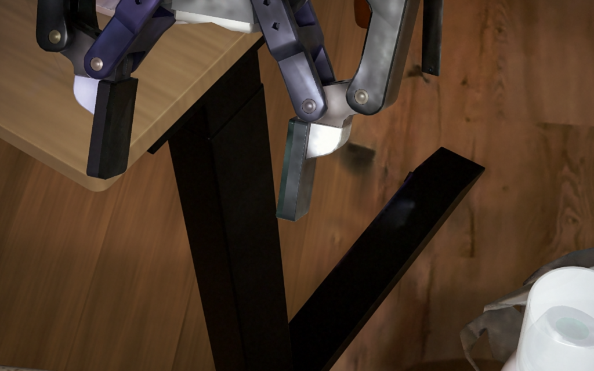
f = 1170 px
Give an estimate of the distance between the point at <132, 268> and the point at <439, 23>. Measure in meters. Leave out the unit.
0.81
Could you estimate how far the point at <165, 80> is from the camera (meters)? Leave out the unit.
0.84
Give an estimate of the distance between the point at <108, 214> and the point at <81, 351>. Measure in meters. Leave out the unit.
0.25
What distance is the point at <108, 214> from the camera at (meters)? Leave out the unit.
1.81
camera to the point at <81, 351> distance pls
Measure in meters. Leave out the unit.
1.66
Find the real distance, not the image one, between the point at <348, 257> and the point at <570, 143>. Measure in meters. Leave out the unit.
0.48
